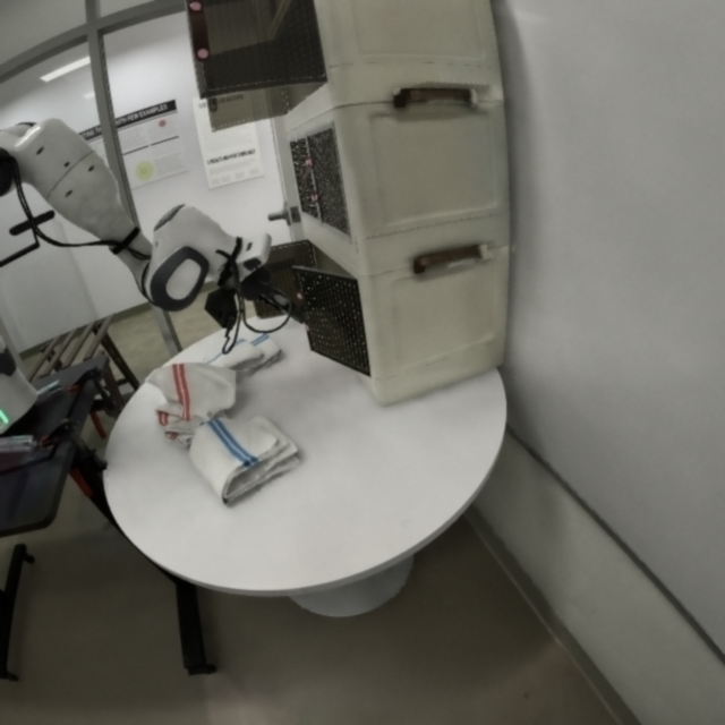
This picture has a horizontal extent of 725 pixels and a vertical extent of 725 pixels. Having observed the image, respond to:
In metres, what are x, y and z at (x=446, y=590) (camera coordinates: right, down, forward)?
(0.273, 0.739, 1.042)

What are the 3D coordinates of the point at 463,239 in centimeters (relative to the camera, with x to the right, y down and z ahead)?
(17.4, -21.0, 60.5)

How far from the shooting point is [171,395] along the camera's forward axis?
691mm

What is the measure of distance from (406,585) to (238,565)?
825 millimetres

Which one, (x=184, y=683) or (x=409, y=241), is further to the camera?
(x=184, y=683)

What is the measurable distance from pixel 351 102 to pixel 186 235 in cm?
32.7

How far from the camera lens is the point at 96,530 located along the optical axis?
4.312 ft

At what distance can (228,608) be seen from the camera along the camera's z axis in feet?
3.418

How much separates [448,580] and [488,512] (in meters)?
0.266

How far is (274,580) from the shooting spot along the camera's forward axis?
1.447 feet

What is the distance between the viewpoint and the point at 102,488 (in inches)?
29.57

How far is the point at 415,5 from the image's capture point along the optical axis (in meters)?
0.377

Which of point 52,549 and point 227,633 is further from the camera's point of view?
point 52,549

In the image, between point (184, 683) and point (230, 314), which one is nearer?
point (230, 314)

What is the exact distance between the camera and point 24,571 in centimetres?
106.8

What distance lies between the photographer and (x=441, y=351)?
709 mm

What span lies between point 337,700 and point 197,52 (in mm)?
1434

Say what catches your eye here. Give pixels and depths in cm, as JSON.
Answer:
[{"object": "cabinet tier", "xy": [444, 156], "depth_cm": 52.2}, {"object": "white stacked cabinet", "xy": [451, 310], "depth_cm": 67.1}, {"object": "white towel", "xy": [218, 454], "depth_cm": 59.3}]
